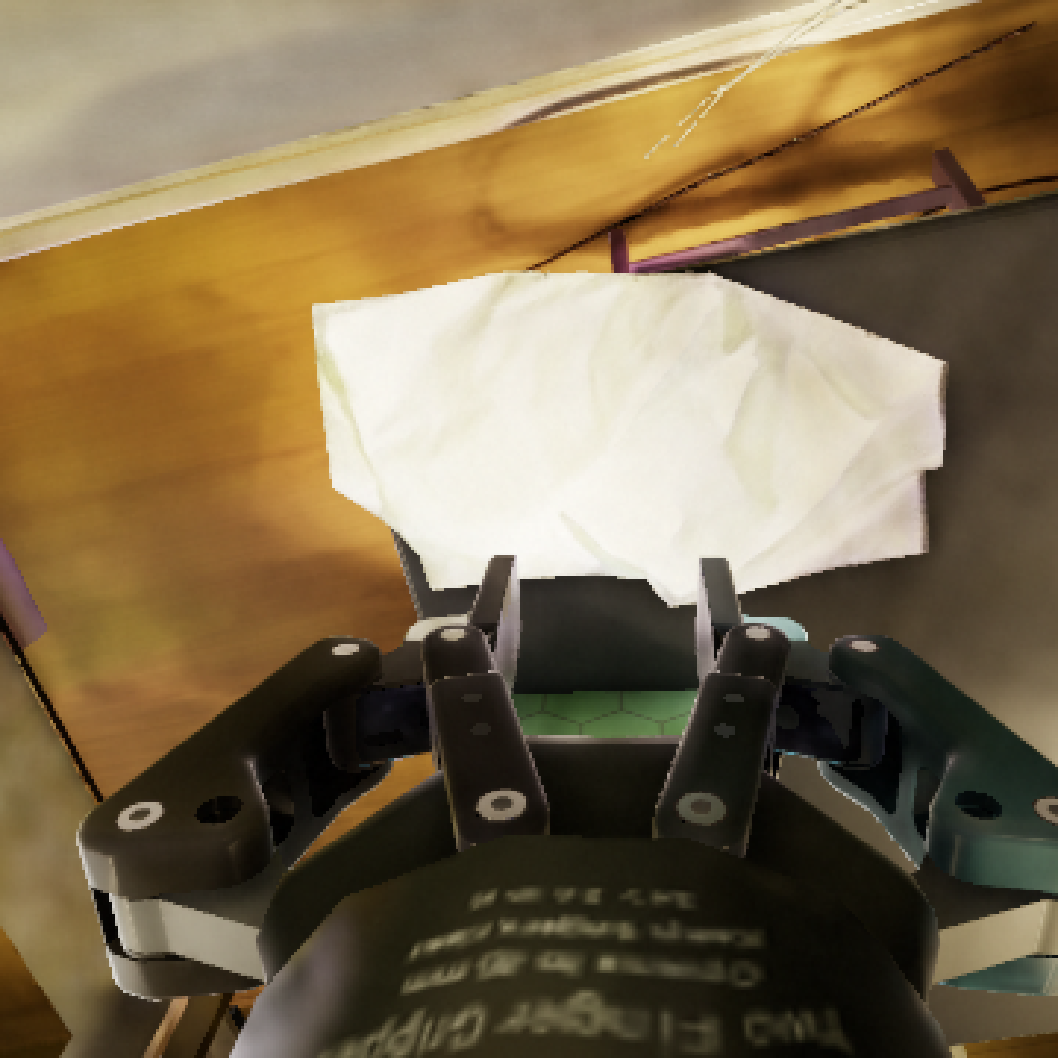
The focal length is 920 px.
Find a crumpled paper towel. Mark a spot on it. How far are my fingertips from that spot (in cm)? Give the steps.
Where the fingertips would meet: at (609, 594), depth ≈ 21.8 cm
Crumpled paper towel: at (580, 427), depth ≈ 29.5 cm
Forward = object depth - fingertip depth = 29.5 - 21.8 = 7.7 cm
Right of the fingertips ≈ -1.0 cm
Down from the fingertips ≈ -4.8 cm
Total distance = √(forward² + right² + down²) = √(7.7² + (-1.0)² + (-4.8)²) = 9.1 cm
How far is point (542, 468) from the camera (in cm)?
30.0
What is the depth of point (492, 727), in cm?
13.4
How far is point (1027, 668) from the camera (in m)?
0.344
